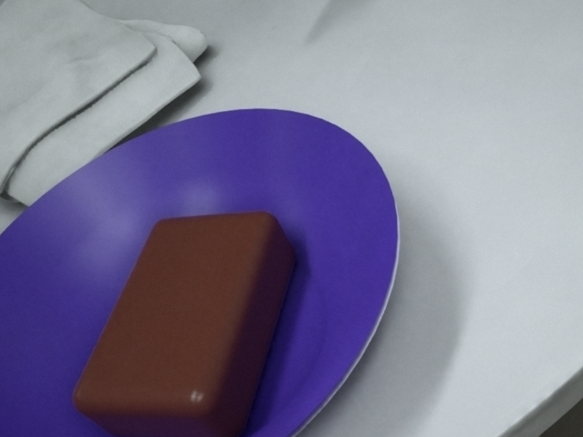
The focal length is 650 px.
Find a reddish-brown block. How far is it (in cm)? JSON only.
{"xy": [203, 356], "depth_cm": 24.2}
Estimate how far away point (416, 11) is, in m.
0.423
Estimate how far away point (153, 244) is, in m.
0.289
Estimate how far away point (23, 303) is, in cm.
29.6
